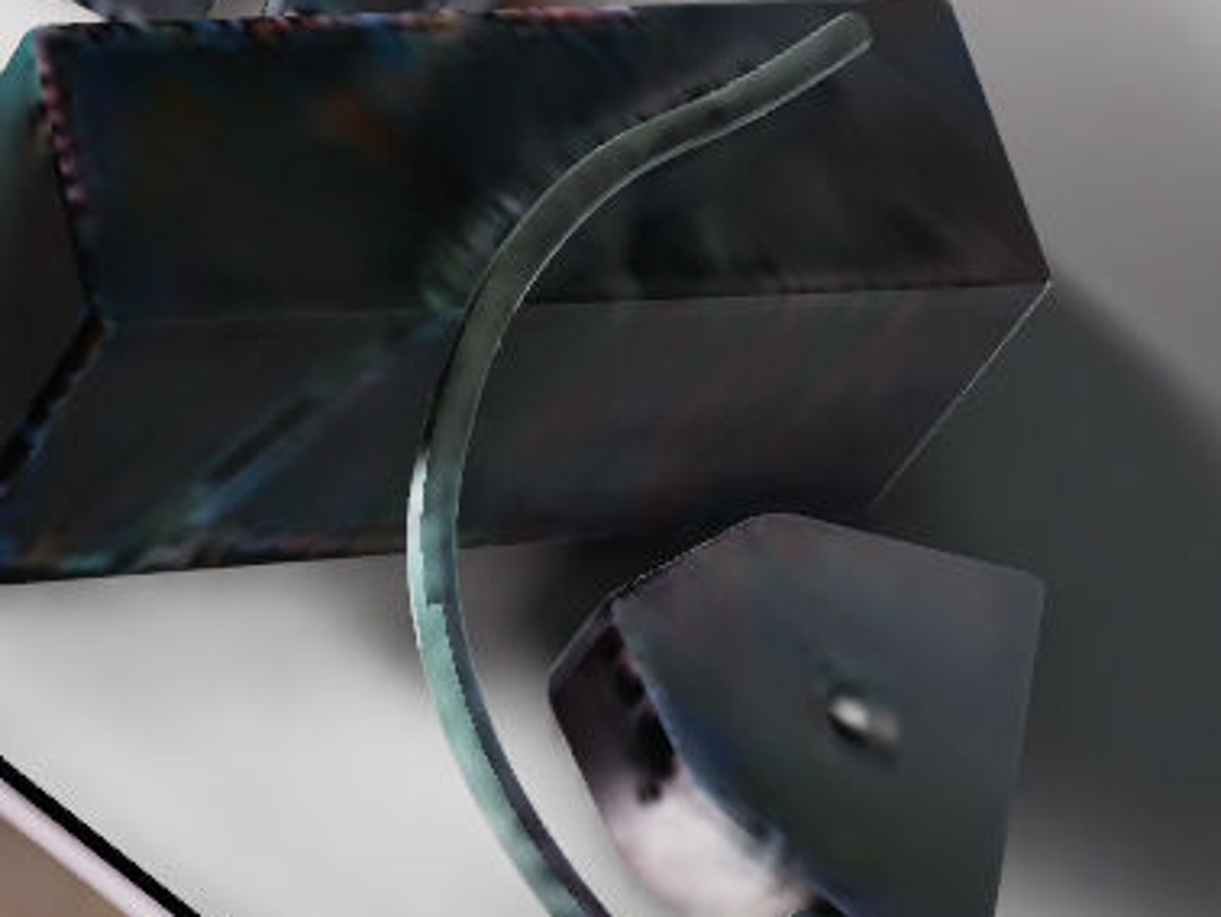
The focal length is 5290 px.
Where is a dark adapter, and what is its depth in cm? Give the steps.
Pixel: (793, 721)
Opposite edges: (575, 758), (1007, 824)
Span in the image = √((1007 - 575)² + (824 - 758)²) = 437 px
Physical span ≈ 6.5 cm
Depth = focal length · physical span / span in the image = 5290 · 6.5 / 437 = 78.7 cm
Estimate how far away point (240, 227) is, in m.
0.722
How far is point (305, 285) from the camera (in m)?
0.721
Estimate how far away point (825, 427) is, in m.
0.816
